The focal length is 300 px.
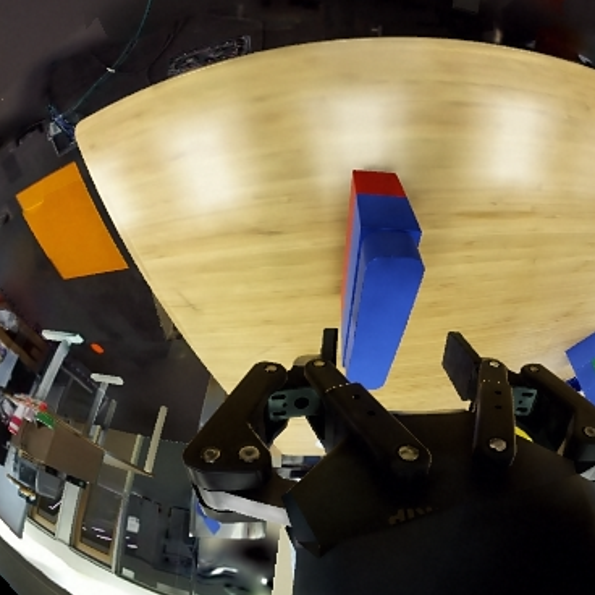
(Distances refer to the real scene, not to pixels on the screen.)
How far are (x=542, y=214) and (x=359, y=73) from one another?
0.189 metres

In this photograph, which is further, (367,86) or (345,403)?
(367,86)

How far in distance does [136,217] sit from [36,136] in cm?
135.6

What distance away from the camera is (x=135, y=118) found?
173 millimetres

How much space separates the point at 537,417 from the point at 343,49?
21.9cm

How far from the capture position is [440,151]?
174 millimetres

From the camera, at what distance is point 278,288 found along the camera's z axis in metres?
0.281

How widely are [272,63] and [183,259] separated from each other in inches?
7.14

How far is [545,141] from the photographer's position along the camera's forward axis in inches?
5.83

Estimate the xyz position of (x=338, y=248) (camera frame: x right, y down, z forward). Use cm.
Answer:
(3.3, -4.0, 24.3)

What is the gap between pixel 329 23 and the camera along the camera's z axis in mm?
610

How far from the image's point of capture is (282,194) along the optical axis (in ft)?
0.698

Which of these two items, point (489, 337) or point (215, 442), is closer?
point (215, 442)

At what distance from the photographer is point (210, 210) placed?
0.745ft

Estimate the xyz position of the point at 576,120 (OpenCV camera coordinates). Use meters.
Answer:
(0.202, -0.132, 0.128)

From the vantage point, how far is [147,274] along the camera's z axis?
283mm

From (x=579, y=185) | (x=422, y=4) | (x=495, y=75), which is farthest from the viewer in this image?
(x=422, y=4)
